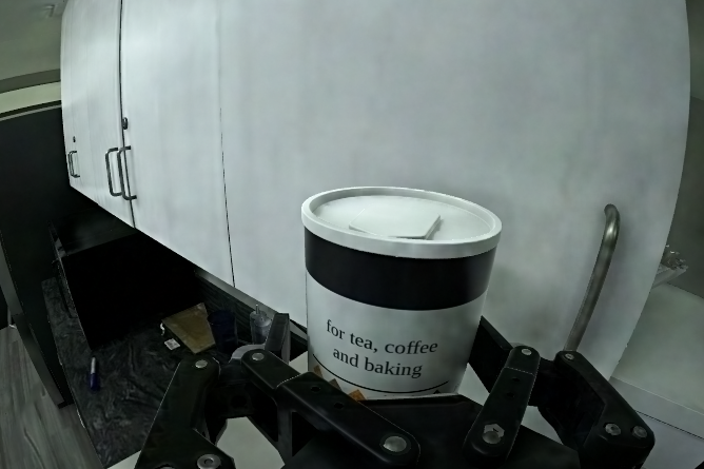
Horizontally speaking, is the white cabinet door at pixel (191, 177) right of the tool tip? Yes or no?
No.
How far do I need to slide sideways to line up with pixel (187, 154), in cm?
20.7 centimetres to the left.
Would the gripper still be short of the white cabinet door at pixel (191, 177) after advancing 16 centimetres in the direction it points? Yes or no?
Yes.
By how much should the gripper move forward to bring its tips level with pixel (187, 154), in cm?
28.8 centimetres.
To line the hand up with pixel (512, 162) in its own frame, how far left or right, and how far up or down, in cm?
8.1 centimetres to the right; 8.5 centimetres up.
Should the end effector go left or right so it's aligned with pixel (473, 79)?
Right.
